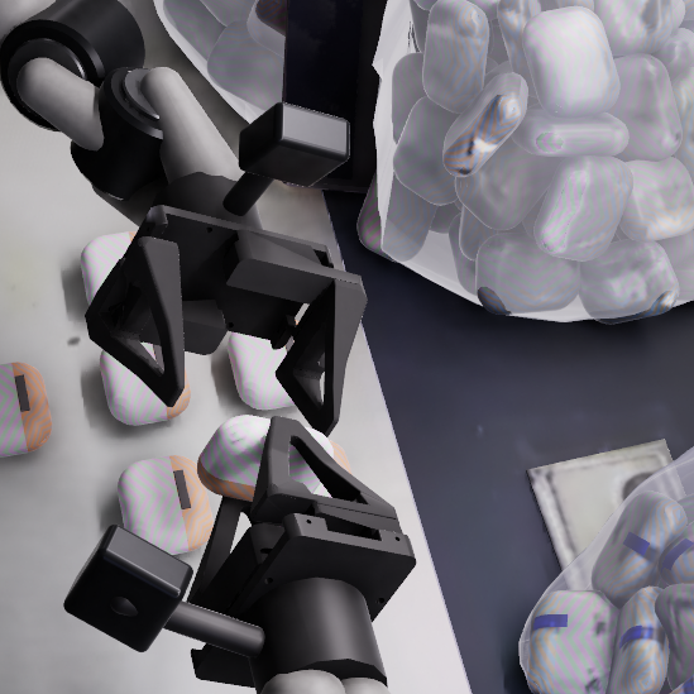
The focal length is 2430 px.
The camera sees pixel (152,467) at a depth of 4.3 feet.
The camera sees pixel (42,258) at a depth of 4.7 feet.
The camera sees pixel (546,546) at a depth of 4.2 feet.
